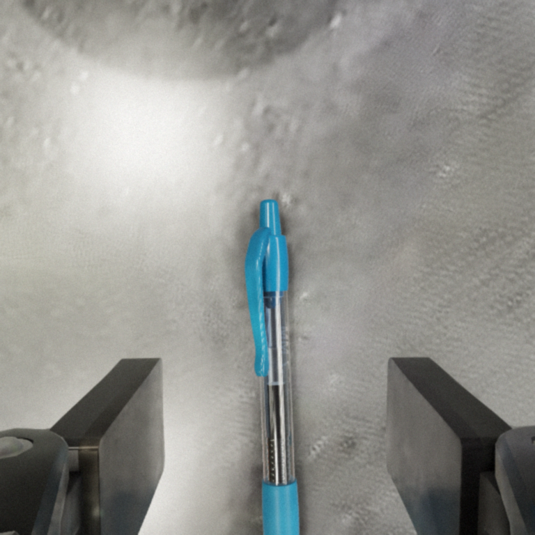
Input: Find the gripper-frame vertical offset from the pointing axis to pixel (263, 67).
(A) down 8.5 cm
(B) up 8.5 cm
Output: (B) up 8.5 cm
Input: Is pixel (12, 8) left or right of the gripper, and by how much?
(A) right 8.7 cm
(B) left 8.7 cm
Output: (B) left 8.7 cm
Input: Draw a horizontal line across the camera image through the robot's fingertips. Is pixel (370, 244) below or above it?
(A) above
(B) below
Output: (A) above
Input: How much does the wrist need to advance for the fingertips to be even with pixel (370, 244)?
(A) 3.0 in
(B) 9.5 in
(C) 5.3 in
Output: (A) 3.0 in
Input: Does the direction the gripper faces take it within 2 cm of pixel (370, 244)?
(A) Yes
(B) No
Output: (B) No
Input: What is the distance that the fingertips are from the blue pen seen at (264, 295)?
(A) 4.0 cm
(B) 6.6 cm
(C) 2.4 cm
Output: (B) 6.6 cm
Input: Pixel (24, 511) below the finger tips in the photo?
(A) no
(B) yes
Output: (B) yes
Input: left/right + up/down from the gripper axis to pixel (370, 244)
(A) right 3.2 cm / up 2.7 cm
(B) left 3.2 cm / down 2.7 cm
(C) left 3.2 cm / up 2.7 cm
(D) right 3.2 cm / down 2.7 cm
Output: (A) right 3.2 cm / up 2.7 cm
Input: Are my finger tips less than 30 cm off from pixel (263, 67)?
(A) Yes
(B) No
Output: (A) Yes
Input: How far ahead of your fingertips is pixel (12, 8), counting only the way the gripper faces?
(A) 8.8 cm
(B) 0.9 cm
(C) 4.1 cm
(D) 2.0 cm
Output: (A) 8.8 cm
